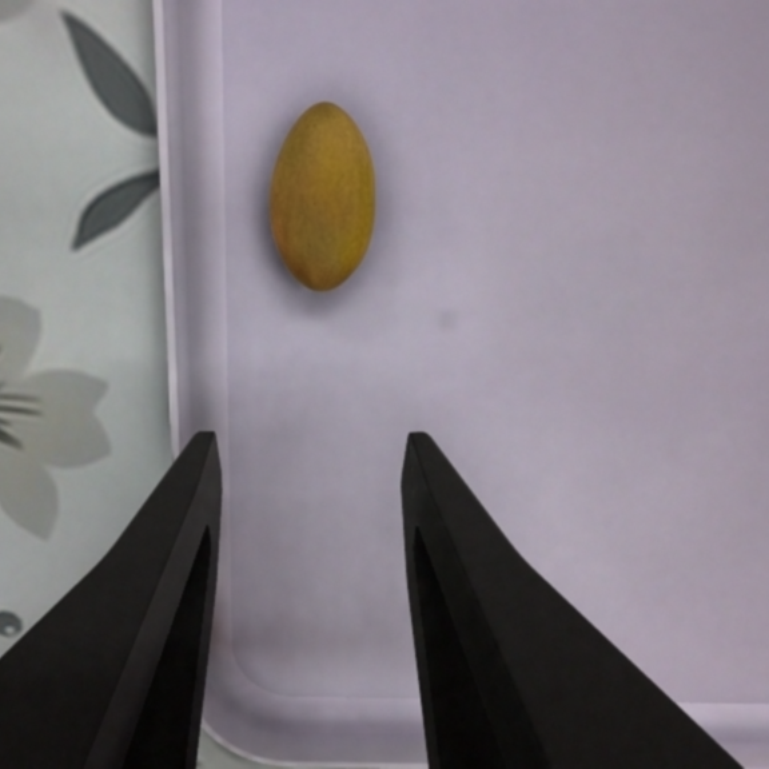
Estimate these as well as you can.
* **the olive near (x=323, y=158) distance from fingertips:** 2 inches.
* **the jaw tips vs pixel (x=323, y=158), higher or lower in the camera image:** Lower.
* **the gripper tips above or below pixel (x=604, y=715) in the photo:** Above.
